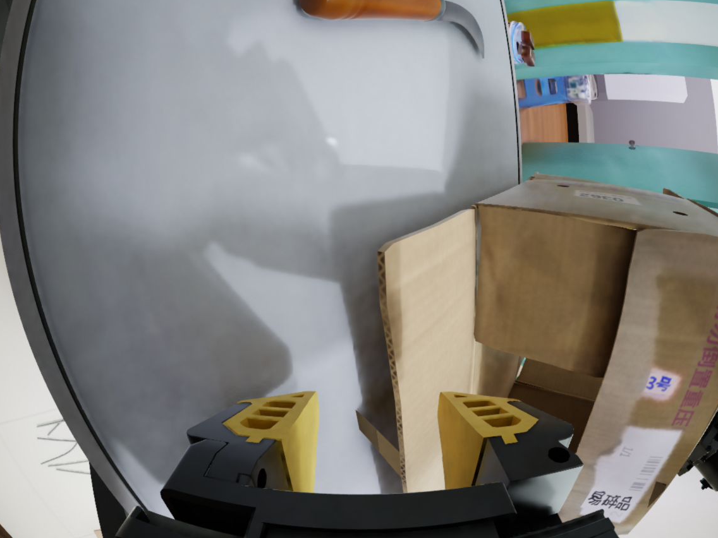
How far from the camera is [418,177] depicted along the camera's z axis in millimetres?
186

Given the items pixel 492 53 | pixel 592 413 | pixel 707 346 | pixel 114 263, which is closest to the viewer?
pixel 114 263

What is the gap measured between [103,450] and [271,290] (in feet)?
0.322

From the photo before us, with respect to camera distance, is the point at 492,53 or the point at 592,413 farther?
the point at 492,53

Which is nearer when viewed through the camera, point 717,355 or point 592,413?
point 717,355

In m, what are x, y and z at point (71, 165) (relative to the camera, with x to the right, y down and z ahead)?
(-0.089, -0.031, 0.069)

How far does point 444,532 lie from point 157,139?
128 mm

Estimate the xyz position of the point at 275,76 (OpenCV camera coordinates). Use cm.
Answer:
(-3.5, -7.7, 11.3)

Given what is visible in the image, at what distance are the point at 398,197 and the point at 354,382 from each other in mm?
106

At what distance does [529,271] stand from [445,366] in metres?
0.078

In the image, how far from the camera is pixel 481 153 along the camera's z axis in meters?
0.241

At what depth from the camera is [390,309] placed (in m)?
0.132

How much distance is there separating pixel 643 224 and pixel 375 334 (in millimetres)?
165

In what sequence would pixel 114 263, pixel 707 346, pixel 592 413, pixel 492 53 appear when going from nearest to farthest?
pixel 114 263 → pixel 707 346 → pixel 592 413 → pixel 492 53

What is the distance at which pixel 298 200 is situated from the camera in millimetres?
132

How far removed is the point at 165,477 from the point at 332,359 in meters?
0.099

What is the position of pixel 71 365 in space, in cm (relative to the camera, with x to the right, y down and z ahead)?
(-9.6, 3.2, 7.5)

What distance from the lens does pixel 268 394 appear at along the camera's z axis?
13.5 centimetres

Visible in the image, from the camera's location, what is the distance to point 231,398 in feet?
0.399

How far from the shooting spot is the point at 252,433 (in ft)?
0.247

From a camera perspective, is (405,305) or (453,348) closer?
(405,305)

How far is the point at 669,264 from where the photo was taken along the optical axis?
118mm

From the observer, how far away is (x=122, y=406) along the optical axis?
8.9 cm
